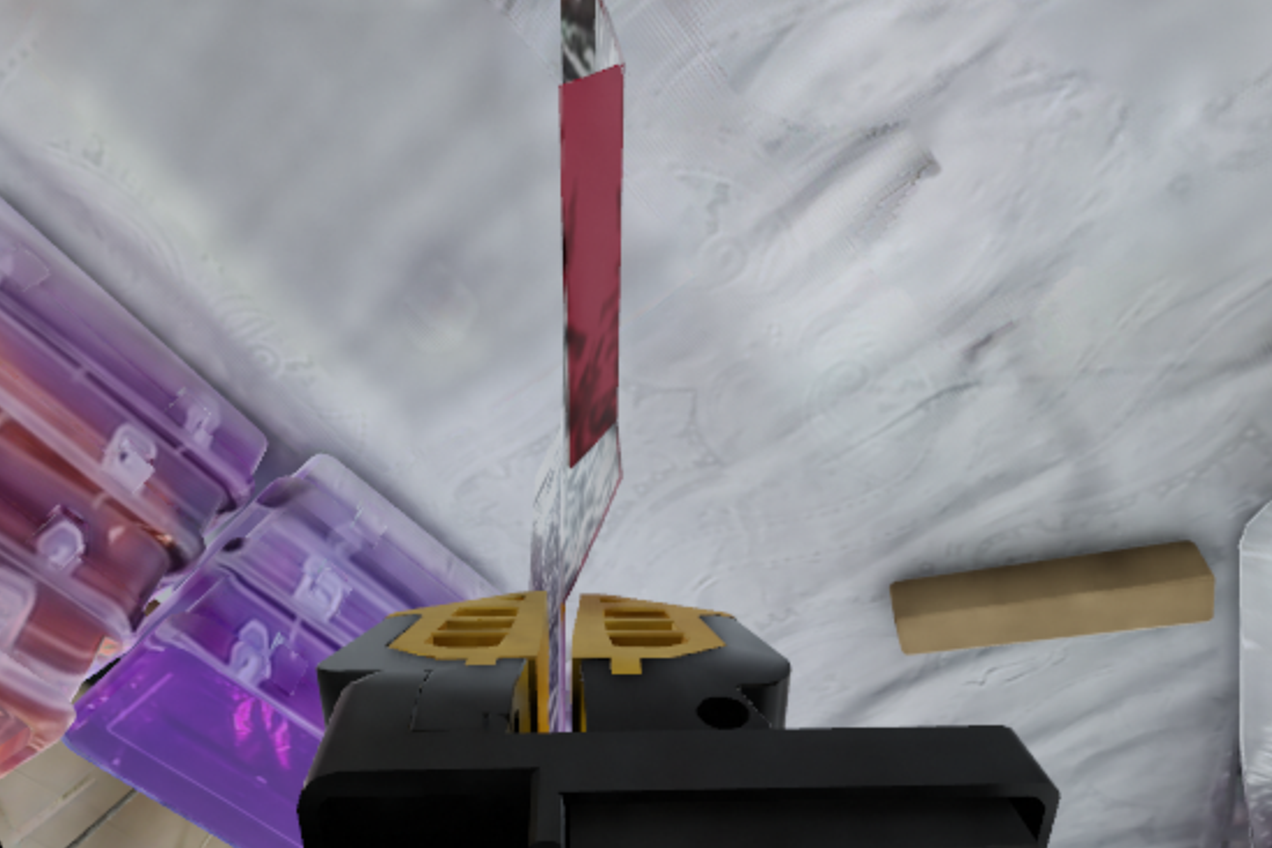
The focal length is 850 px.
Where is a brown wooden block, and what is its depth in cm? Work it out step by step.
Pixel: (1159, 571)
Edges: (1049, 560), (1059, 639)
Size in pixels = sqrt((1059 - 1049)^2 + (639 - 560)^2) = 80 px
Real size ≈ 3.3 cm
Distance from the camera = focal length * real size / size in pixels = 850 * 3.3 / 80 = 35.1 cm
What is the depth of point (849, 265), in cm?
30.2
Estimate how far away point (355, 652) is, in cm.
10.9
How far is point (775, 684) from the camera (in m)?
0.10
